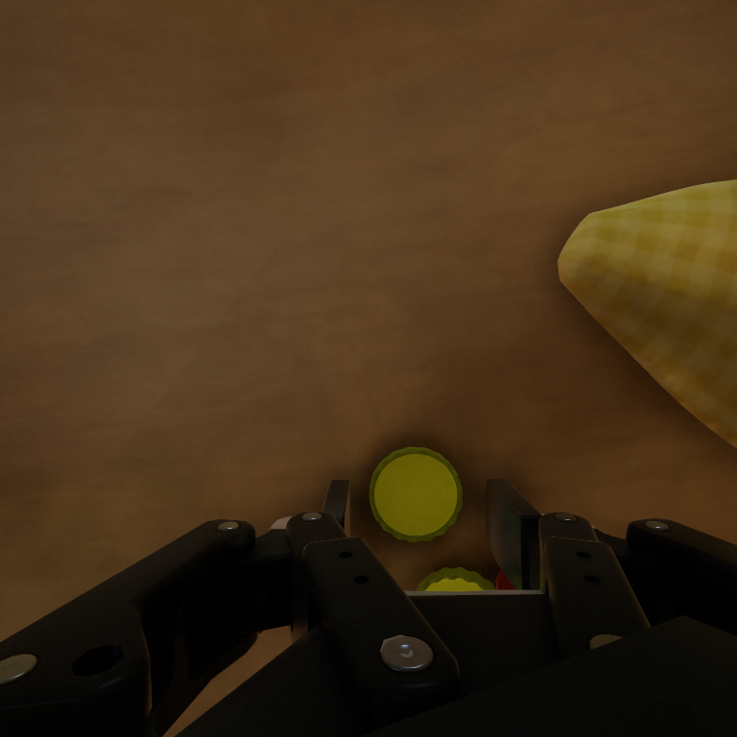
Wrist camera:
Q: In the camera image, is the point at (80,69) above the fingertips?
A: yes
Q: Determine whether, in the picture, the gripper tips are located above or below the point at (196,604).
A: above
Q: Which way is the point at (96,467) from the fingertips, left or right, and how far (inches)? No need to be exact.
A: left: 4
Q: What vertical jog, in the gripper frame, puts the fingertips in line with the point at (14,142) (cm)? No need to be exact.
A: up: 13
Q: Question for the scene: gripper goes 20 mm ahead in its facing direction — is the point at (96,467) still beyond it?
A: no
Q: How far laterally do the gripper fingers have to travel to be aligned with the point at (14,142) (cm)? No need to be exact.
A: left: 14
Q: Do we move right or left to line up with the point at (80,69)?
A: left
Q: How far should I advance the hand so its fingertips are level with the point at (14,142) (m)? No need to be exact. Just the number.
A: 0.01
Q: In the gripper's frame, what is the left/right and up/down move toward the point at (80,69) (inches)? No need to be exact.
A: left: 5; up: 6
